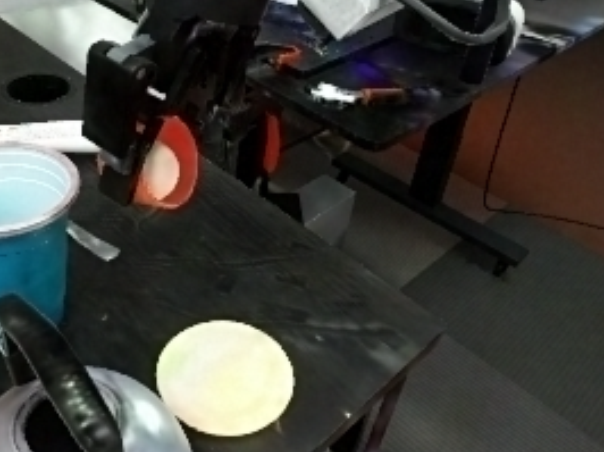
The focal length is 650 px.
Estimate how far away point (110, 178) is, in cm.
38.1
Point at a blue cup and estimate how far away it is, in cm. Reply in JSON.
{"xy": [5, 189], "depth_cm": 47.1}
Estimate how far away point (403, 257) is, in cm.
173.1
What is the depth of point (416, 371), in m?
1.430
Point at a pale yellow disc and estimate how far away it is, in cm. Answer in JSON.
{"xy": [241, 360], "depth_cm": 47.4}
